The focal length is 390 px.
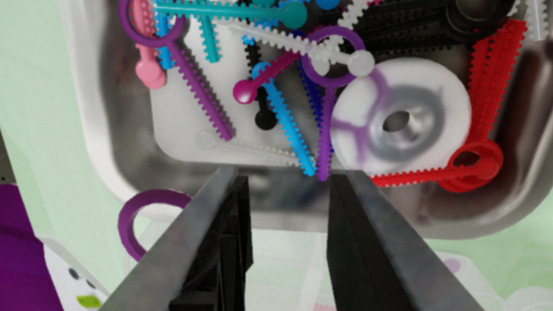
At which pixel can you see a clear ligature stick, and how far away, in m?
(362, 65), 0.161 m

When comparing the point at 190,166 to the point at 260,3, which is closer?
the point at 260,3

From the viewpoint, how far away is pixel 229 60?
0.592ft

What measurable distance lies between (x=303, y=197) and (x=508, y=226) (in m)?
0.10

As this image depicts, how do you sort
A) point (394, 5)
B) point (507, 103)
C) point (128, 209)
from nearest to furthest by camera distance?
point (128, 209), point (394, 5), point (507, 103)

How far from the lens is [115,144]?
17.9 cm

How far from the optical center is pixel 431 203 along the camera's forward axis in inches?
7.71

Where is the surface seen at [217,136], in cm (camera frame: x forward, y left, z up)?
(19.8, 3.0, 1.0)

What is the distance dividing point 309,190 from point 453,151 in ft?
0.23

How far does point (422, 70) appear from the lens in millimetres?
167

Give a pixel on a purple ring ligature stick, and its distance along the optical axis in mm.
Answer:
(306, 66), 168 mm

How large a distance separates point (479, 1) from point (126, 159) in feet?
0.56

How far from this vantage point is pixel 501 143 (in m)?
0.19

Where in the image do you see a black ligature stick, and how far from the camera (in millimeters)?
(469, 38), 162 millimeters

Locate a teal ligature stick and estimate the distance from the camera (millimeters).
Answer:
(294, 19), 162 millimeters

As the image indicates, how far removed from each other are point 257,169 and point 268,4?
0.268 feet

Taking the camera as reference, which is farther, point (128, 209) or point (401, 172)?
point (401, 172)

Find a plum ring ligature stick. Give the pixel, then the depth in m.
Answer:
(199, 89), 0.179 m

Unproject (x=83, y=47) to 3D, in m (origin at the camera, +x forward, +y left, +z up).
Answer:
(0.156, 0.077, 0.043)

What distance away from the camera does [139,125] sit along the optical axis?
7.58 inches

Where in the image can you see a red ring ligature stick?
(518, 33)

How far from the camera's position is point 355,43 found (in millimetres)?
160

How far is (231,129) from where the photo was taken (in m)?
0.19
